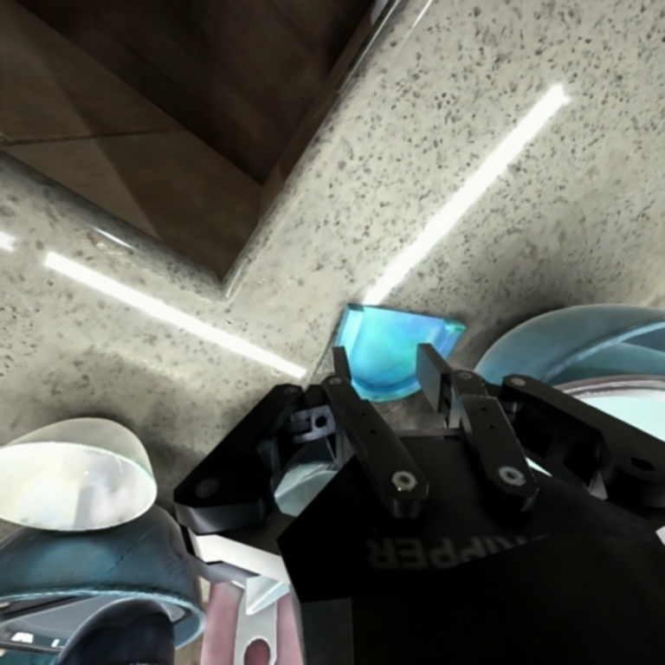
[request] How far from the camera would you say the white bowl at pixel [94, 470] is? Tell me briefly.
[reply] The white bowl at pixel [94, 470] sits about 303 mm away.
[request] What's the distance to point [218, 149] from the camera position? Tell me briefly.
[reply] Looks like 882 mm.
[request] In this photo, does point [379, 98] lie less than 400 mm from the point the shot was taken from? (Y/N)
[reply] Y
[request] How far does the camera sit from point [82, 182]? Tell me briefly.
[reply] It's 275 mm away.
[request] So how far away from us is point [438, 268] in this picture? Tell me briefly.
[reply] It's roughly 255 mm from the lens.
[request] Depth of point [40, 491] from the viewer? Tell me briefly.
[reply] It's 276 mm away.
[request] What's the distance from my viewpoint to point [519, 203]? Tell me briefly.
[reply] Looks like 234 mm.
